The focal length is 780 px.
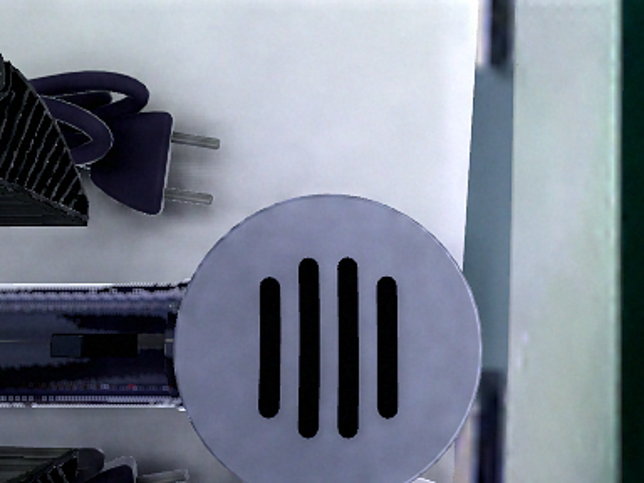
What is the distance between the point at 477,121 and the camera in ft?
0.975

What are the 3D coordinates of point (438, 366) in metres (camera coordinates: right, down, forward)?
(0.026, 0.028, 0.173)

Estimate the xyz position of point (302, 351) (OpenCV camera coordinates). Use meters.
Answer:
(-0.004, 0.025, 0.180)

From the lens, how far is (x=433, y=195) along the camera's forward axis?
29.0cm

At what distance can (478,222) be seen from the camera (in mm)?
293

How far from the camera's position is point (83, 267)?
0.268 meters

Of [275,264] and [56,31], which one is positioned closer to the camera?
[275,264]

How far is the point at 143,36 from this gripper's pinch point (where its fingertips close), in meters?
0.130

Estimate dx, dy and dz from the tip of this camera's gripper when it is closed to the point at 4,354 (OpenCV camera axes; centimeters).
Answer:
(-1.2, 0.7, 1.2)

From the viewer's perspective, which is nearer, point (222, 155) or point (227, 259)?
point (227, 259)

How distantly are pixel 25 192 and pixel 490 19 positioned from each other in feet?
0.674

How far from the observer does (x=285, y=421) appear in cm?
17.7

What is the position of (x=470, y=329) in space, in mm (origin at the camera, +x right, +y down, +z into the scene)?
(33, 20, 171)

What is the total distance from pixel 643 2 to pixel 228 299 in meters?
0.240

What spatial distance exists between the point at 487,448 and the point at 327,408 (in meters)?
0.128

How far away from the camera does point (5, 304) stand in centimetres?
20.9

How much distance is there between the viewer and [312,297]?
18.1cm

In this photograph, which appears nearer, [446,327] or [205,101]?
[446,327]

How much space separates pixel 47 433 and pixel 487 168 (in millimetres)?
182

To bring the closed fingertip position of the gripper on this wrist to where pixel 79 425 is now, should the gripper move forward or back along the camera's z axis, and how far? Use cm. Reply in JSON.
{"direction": "forward", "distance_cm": 7.0}

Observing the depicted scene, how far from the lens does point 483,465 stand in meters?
0.283

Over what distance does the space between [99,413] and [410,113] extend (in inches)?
6.03

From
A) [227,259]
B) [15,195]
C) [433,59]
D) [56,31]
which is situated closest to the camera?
[15,195]

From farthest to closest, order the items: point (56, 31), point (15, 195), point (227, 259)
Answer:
point (56, 31), point (227, 259), point (15, 195)

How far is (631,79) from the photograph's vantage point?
0.317 meters

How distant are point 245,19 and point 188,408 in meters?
0.162

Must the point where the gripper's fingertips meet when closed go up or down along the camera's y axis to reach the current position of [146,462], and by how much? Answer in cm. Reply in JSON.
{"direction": "down", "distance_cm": 5.1}
